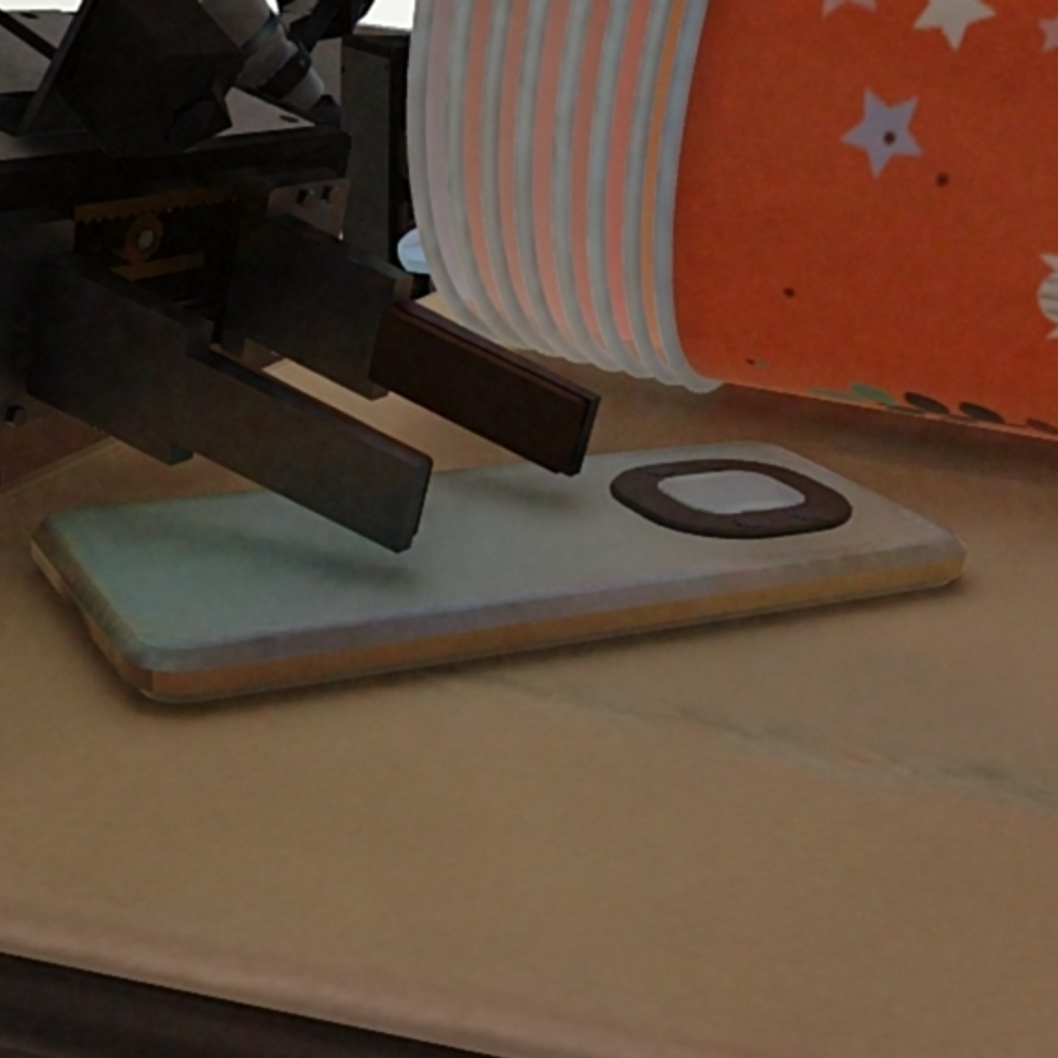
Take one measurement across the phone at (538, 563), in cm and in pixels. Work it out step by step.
True size ~ 16.0 cm
Edges: (72, 610), (938, 524)
Size in the image = sqrt((938 - 72)**2 + (610 - 524)**2) = 870 px
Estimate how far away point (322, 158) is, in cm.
38.6
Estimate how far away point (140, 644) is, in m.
0.267
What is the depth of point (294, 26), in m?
1.161
